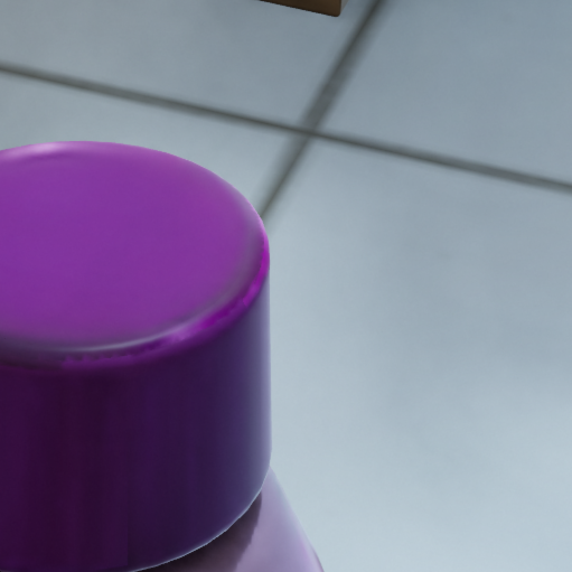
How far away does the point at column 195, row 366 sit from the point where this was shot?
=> It's 0.408 m away.
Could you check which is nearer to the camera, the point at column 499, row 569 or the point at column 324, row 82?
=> The point at column 499, row 569 is in front.
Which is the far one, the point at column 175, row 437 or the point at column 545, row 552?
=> The point at column 545, row 552, it's more distant.
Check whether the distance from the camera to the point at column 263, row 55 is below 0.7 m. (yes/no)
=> No.
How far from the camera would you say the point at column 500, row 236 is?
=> It's roughly 0.878 m from the lens.
